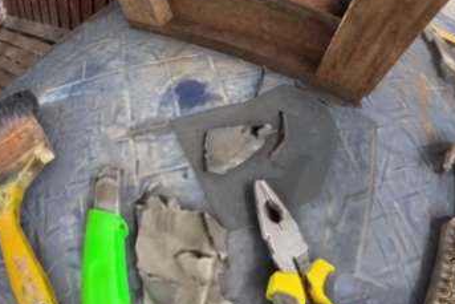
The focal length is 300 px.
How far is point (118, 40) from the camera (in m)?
0.289
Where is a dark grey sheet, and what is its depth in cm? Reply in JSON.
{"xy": [303, 153], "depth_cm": 22.7}
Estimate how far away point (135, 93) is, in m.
0.251
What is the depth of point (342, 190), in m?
0.217
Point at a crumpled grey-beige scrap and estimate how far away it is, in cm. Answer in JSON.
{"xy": [174, 280], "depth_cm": 17.7}
